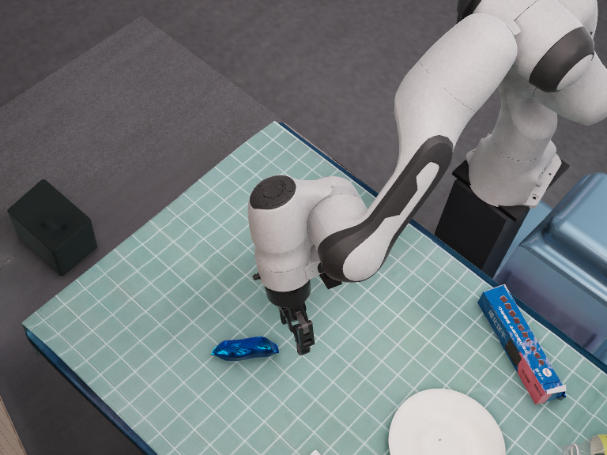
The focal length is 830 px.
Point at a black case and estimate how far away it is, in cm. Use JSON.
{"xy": [46, 208], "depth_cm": 238.8}
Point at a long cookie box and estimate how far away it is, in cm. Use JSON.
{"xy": [518, 344], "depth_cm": 152.8}
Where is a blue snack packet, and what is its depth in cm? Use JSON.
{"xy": [236, 346], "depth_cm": 150.4}
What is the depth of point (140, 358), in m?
1.515
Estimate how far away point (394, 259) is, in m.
1.669
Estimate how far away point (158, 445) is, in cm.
143.0
